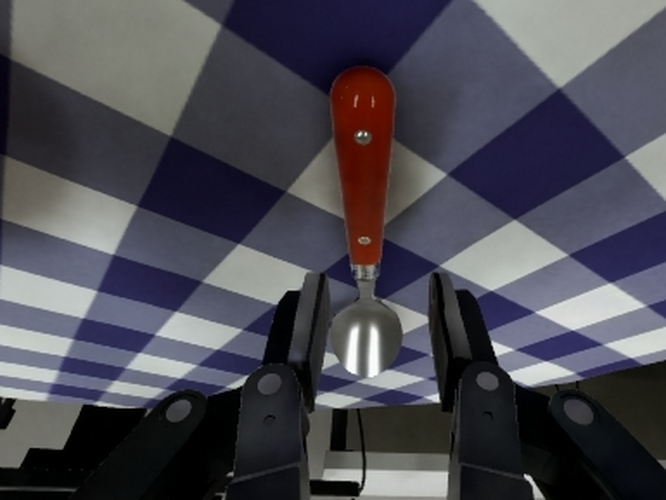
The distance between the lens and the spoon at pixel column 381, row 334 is two hundred twenty-seven millimetres.
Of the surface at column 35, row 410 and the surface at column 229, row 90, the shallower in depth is the surface at column 229, row 90.
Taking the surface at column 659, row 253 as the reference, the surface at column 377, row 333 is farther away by seventy-three millimetres.
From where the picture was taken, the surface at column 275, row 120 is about one hundred fifteen millimetres away.
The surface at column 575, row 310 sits two hundred five millimetres from the camera.
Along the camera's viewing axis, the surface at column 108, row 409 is five hundred fifty-five millimetres out.
